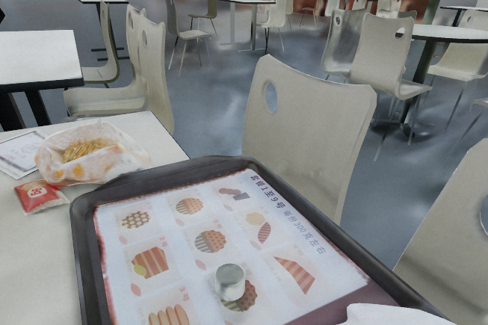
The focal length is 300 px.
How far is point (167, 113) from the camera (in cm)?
135.3
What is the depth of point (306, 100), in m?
0.633
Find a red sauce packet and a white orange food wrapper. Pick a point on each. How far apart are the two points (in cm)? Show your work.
Red sauce packet: at (27, 194), depth ≈ 43.9 cm
White orange food wrapper: at (128, 160), depth ≈ 45.7 cm
Gap across the image ≈ 15.2 cm
Depth gap = 45.7 − 43.9 = 1.8 cm
Distance = √(gap across the image² + depth gap²) = √(15.2² + 1.8²) = 15.3 cm
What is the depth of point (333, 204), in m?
0.604
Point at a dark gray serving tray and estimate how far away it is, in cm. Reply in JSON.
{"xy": [202, 165], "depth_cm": 48.6}
